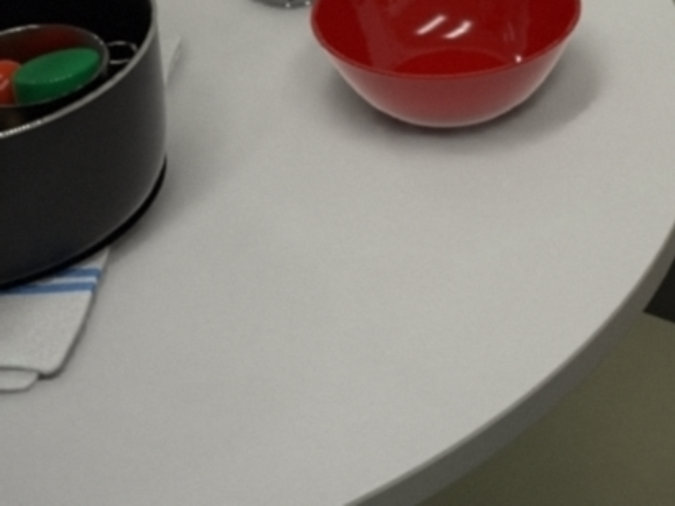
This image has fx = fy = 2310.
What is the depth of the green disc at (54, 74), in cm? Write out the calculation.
Physical size: about 5.0 cm
Edges: (13, 88), (99, 59)
Size in pixels = sqrt((99 - 13)^2 + (88 - 59)^2) = 91 px
Depth = focal length * physical size / size in pixels = 2310 * 5.0 / 91 = 126.9 cm
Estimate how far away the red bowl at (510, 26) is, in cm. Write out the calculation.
Physical size: about 15.2 cm
Edges: (315, 36), (571, 36)
Size in pixels = 571 - 315 = 256 px
Depth = focal length * physical size / size in pixels = 2310 * 15.2 / 256 = 137.2 cm
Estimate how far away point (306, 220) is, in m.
1.283
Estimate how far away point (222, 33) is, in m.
1.469
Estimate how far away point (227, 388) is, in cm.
115.8
